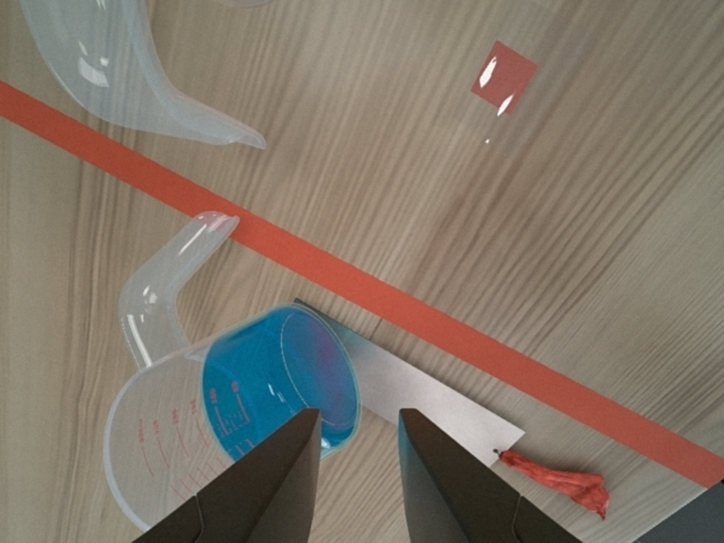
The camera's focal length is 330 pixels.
The point at (710, 115) and the point at (34, 316): how much farther off is the second one? Tell me briefly.
by 5 inches
What's the z-distance of the empty clear measuring cup near (135, 80) from the camera? Tell me briefly.
It's roughly 4 inches from the lens.
How far is the point at (119, 364) from where the picture was taken? Tell me briefly.
Somewhere near 10 inches.
Give an estimate of the distance between the point at (542, 311) and the point at (710, 115). Tell me briefly.
Around 4 inches, point to point.
